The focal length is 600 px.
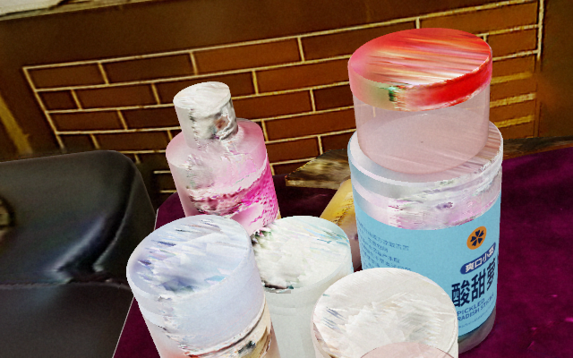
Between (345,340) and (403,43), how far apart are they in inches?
7.56

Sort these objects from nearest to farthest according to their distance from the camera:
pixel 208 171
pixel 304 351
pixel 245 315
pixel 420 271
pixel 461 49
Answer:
pixel 245 315 → pixel 461 49 → pixel 420 271 → pixel 304 351 → pixel 208 171

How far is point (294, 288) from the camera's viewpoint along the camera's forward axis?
16.08 inches

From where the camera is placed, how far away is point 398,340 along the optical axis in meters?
0.353

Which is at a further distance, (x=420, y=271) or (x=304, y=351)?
(x=304, y=351)

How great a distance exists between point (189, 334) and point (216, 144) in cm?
19.1

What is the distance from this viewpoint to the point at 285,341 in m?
0.439

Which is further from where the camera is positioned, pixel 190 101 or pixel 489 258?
pixel 190 101

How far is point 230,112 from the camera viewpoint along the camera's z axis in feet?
1.594

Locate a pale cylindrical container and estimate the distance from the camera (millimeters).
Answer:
(207,279), 327 millimeters

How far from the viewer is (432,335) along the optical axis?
13.88 inches

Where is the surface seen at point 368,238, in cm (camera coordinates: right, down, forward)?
(5.8, 4.3, 43.0)

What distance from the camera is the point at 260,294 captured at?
0.359 meters

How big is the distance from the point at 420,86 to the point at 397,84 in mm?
13

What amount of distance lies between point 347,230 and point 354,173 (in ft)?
0.433

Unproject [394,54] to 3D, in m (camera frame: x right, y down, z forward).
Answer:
(0.068, -0.079, 0.380)

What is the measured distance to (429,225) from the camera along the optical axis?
1.276 ft

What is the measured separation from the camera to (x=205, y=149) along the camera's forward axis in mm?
489
